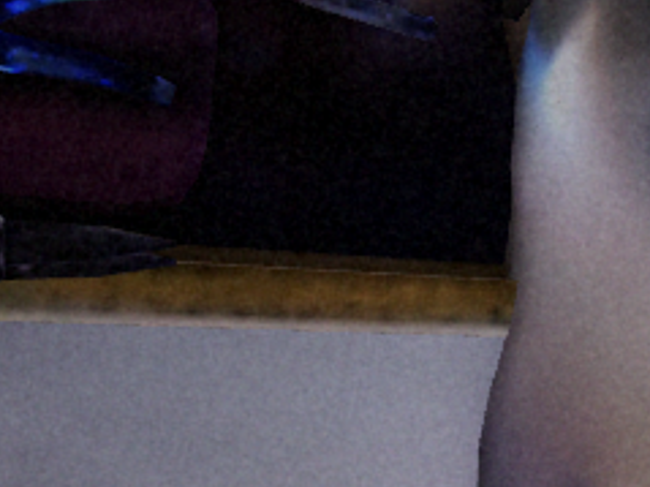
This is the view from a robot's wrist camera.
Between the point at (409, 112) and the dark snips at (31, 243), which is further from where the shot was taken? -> The point at (409, 112), by depth.
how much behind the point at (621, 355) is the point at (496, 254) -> 155 millimeters behind.
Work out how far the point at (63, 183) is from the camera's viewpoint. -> About 357 millimeters.
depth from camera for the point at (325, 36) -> Maybe 412 millimeters.
